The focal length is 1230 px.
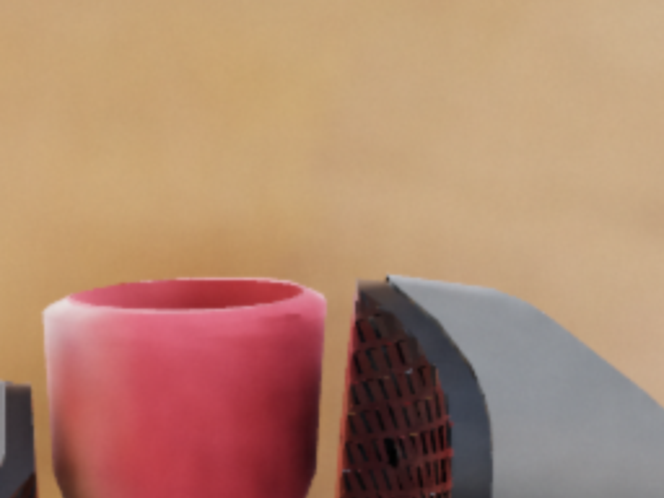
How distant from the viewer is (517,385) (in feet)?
0.275

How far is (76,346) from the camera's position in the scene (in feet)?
0.326

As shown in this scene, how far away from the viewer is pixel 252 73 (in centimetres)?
16.0

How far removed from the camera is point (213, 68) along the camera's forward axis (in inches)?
6.27

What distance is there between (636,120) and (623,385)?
8.7 centimetres

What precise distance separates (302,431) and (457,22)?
75mm

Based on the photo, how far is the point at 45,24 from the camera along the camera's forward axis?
15.7 cm

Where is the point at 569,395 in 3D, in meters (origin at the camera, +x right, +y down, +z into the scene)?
(0.015, 0.010, 0.084)

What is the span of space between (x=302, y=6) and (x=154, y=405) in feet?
0.254

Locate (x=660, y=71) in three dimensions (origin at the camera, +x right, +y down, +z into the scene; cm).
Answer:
(4.2, -2.3, 16.6)

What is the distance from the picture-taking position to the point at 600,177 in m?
0.165

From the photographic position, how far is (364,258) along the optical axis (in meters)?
0.161

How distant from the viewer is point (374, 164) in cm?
16.1

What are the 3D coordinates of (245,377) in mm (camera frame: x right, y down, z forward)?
(-7, 10, 100)

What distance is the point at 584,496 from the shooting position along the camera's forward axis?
0.259 feet
